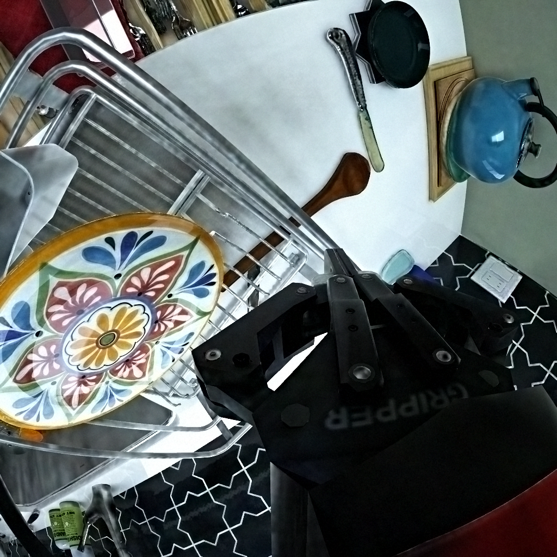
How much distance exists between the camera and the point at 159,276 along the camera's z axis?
22.6cm

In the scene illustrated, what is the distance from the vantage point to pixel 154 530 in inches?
18.00

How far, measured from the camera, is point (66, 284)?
0.473ft

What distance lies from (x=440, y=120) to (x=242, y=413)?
0.53 metres

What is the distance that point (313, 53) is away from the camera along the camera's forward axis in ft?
0.82

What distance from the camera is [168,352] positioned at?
31.3 cm

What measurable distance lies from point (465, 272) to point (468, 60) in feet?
1.71

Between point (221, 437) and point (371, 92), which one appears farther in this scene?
point (221, 437)

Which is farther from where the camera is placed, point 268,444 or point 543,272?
point 543,272

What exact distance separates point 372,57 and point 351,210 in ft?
0.76

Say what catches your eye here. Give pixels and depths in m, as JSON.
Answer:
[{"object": "long utensil", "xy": [336, 39], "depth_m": 0.240}, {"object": "silver dish rack", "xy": [50, 97], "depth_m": 0.120}, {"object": "green plate", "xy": [448, 161], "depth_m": 0.418}, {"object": "black dish", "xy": [398, 27], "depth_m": 0.252}, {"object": "faucet", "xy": [100, 500], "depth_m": 0.437}, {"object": "spoon", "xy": [348, 180], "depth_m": 0.373}]

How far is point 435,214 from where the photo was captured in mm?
578

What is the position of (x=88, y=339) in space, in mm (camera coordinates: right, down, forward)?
(-160, 52, 201)

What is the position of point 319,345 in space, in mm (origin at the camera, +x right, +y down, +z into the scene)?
(14, 22, 93)

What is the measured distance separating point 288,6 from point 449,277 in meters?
0.69

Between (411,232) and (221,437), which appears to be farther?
(221,437)

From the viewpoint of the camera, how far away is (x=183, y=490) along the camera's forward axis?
1.710 ft

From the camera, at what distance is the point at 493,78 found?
30.6cm
